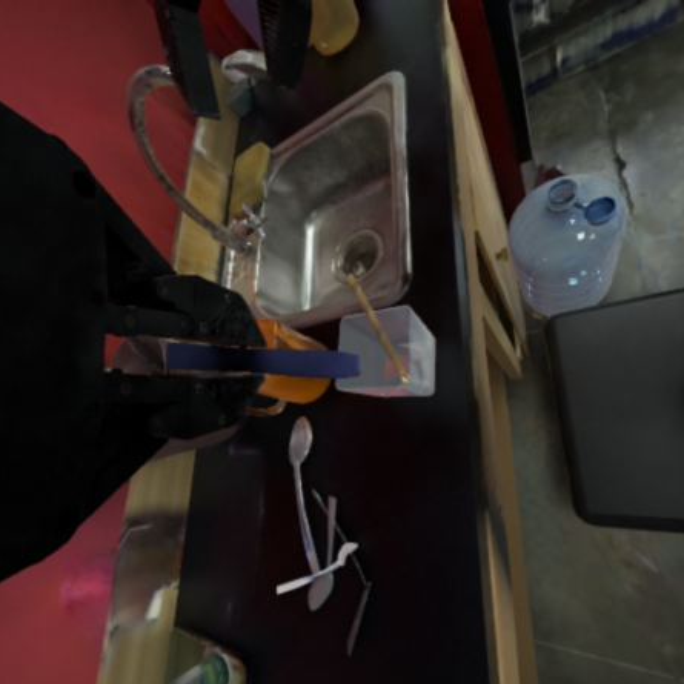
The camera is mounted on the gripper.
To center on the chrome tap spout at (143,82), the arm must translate left.
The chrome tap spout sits 13.0 in from the camera.
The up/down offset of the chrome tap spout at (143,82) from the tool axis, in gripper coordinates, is 11.4 in up.
